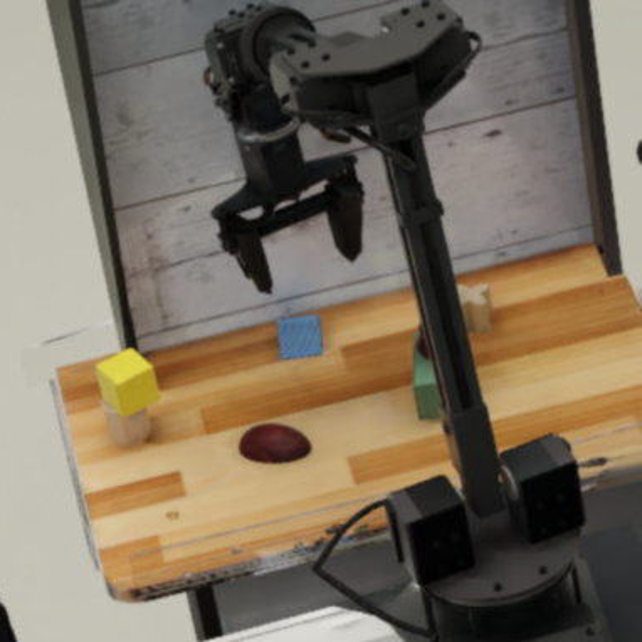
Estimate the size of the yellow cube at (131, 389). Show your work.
Real span: about 4.0 cm
Edge pixels: (114, 355), (141, 409)
Span in the image = sqrt((141 - 114)^2 + (409 - 355)^2) = 60 px
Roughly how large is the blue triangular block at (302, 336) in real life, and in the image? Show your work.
Real span: about 3.0 cm
Edge pixels: (279, 340), (322, 334)
Span in the image = sqrt((322 - 279)^2 + (340 - 334)^2) = 43 px
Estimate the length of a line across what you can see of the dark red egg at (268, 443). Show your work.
Real span: about 4.8 cm
Edge pixels: (238, 443), (310, 443)
Span in the image = 310 - 238 = 72 px
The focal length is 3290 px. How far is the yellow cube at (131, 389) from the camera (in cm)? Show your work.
Depth = focal length * real span / span in the image = 3290 * 4.0 / 60 = 219.3 cm
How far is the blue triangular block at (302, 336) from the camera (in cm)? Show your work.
Depth = focal length * real span / span in the image = 3290 * 3.0 / 43 = 229.5 cm
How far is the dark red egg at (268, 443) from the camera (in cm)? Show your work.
Depth = focal length * real span / span in the image = 3290 * 4.8 / 72 = 219.3 cm
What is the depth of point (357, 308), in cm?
228.7
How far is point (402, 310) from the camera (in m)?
2.276
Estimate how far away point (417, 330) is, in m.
2.254
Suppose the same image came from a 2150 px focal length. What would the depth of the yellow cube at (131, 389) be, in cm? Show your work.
Depth = focal length * real span / span in the image = 2150 * 4.0 / 60 = 143.3 cm
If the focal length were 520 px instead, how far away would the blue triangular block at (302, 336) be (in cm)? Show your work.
Depth = focal length * real span / span in the image = 520 * 3.0 / 43 = 36.3 cm
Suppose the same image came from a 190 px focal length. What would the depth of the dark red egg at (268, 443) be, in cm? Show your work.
Depth = focal length * real span / span in the image = 190 * 4.8 / 72 = 12.7 cm
